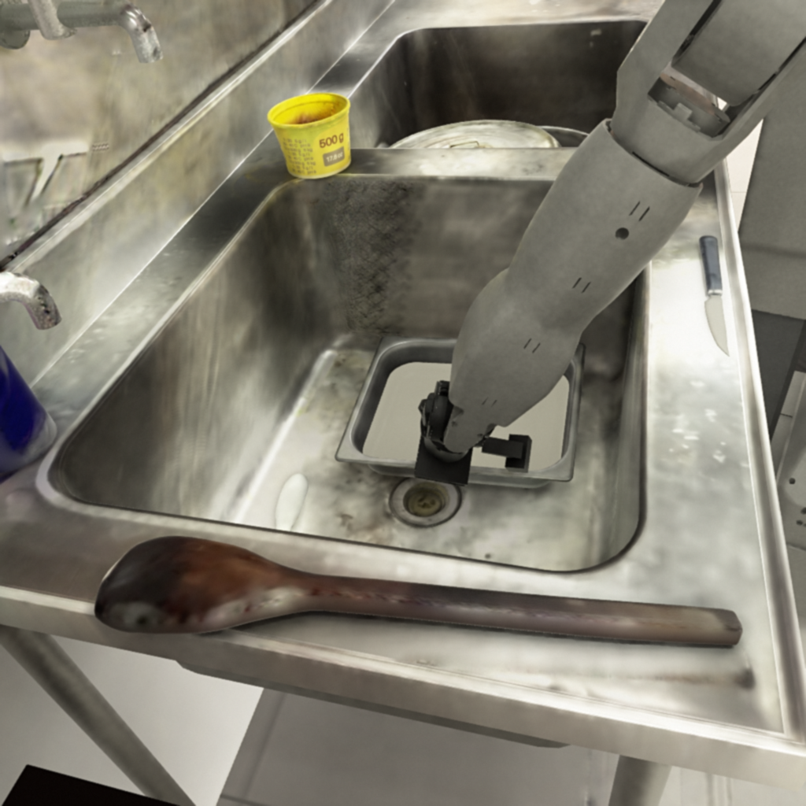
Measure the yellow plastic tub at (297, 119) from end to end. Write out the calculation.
Real size ≈ 10.6 cm
Edges: (276, 136), (349, 135)
Size in the image = sqrt((349 - 276)^2 + (136 - 135)^2) = 73 px
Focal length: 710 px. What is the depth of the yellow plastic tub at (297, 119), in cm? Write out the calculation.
Distance from the camera = focal length * real size / size in the image = 710 * 10.6 / 73 = 103.1 cm
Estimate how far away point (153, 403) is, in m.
0.799
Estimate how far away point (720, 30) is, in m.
0.463
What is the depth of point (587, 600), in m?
0.473
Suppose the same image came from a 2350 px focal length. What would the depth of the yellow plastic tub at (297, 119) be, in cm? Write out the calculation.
Distance from the camera = focal length * real size / size in the image = 2350 * 10.6 / 73 = 341.2 cm
